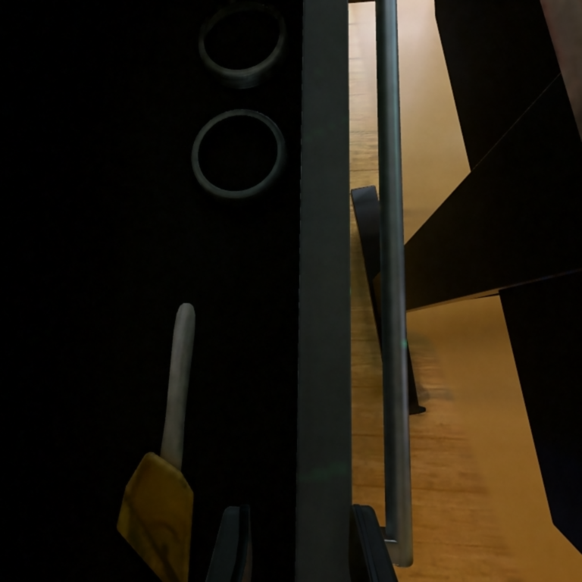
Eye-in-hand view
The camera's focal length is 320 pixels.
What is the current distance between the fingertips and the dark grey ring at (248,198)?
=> Roughly 249 millimeters
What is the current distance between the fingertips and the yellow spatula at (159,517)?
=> Roughly 232 millimeters
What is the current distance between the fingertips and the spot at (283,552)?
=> Roughly 214 millimeters
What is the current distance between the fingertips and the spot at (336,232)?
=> Roughly 111 millimeters
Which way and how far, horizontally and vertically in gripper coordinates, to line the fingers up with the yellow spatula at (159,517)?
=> Left: 110 millimeters, down: 138 millimeters
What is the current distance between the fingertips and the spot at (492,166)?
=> Roughly 259 millimeters
